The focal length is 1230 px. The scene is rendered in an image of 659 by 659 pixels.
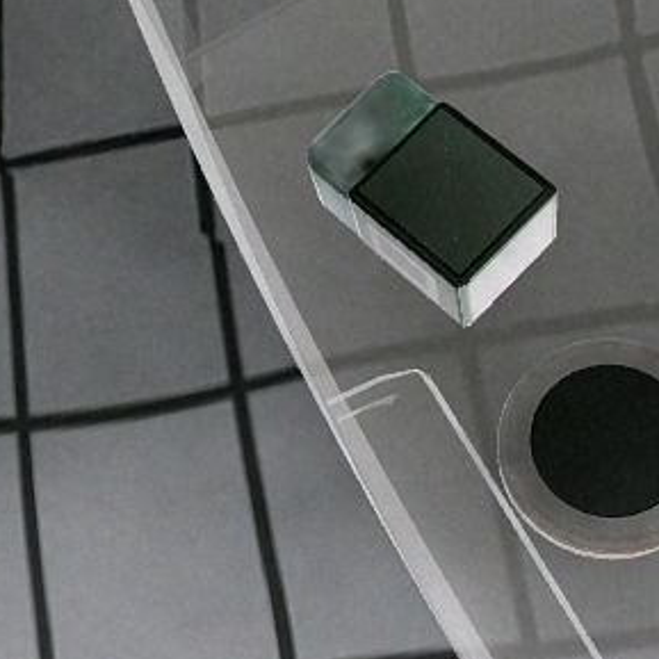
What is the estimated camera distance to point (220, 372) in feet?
0.66

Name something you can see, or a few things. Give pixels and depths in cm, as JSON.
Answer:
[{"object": "small rectangular block", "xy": [397, 181], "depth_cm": 17.0}]

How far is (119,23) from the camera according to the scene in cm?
22.9

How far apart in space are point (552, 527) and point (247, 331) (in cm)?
6.6

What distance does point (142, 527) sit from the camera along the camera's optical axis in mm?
195

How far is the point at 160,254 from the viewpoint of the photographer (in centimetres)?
21.2

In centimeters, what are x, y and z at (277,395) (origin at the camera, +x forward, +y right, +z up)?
(19.9, -0.8, -1.1)

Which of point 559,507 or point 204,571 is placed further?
point 204,571

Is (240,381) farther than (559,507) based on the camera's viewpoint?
Yes

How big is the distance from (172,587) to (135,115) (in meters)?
0.09

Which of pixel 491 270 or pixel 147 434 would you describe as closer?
pixel 491 270

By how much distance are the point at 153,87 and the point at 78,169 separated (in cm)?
2.0

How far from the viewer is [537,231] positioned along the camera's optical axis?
0.561 ft

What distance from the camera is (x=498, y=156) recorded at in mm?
169

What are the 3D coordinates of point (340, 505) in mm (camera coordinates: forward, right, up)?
(191, 2, -27)

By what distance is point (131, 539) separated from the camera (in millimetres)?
195

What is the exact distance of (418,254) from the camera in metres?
0.17
